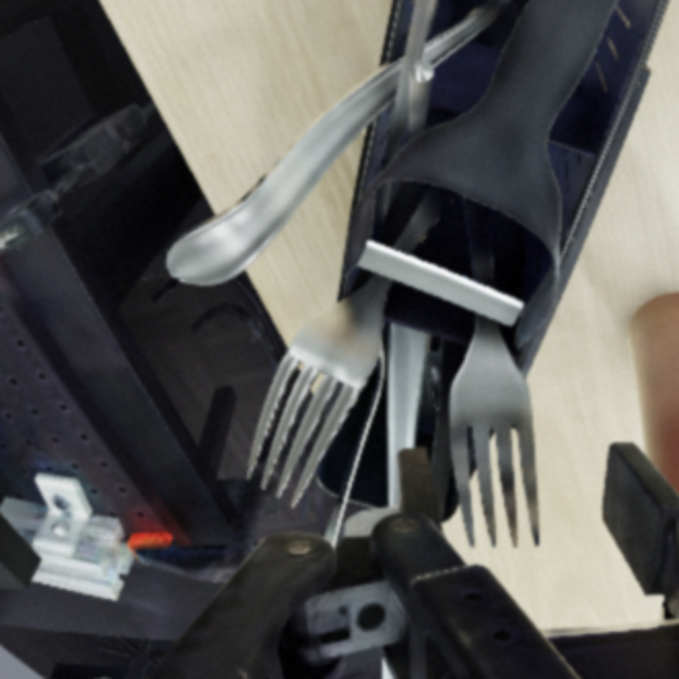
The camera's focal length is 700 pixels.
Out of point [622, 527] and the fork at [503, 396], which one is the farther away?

fork at [503, 396]

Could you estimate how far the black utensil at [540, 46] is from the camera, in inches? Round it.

6

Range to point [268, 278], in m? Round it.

0.36

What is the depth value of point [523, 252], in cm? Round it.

26

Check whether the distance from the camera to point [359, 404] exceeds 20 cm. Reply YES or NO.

YES.

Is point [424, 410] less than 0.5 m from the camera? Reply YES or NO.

YES.

